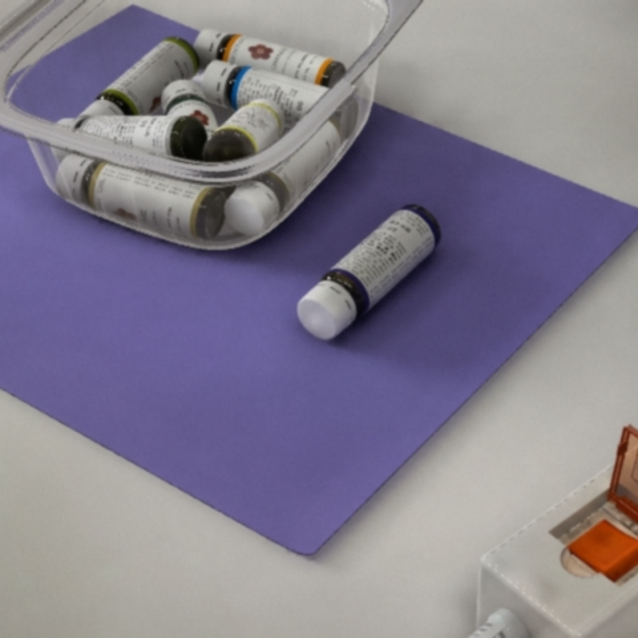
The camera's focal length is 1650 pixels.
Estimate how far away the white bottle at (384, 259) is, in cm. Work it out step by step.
True span ≈ 2.4 cm
Opposite edges: (366, 238), (402, 279)
Apparent span = sqrt((402 - 366)^2 + (279 - 238)^2) = 55 px
Depth = focal length * true span / apparent span = 1650 * 2.4 / 55 = 72.0 cm
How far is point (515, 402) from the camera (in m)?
0.673
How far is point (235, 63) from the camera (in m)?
0.828
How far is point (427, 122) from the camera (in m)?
0.825
